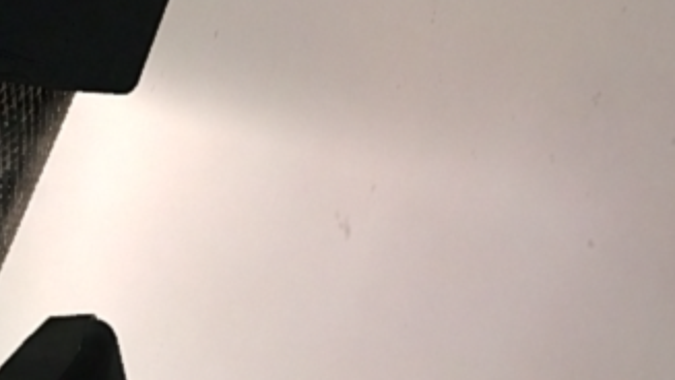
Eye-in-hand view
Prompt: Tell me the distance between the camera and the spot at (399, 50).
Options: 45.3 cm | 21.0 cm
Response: 45.3 cm

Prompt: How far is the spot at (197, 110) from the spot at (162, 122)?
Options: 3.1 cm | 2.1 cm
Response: 3.1 cm

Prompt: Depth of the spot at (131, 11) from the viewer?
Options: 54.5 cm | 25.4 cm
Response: 25.4 cm

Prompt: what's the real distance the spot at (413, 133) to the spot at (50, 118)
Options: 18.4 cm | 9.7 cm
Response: 18.4 cm

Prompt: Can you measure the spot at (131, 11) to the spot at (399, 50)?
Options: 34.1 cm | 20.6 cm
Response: 20.6 cm

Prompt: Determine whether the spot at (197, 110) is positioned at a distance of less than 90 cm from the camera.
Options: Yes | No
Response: Yes

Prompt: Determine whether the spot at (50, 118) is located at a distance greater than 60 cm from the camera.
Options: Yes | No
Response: No

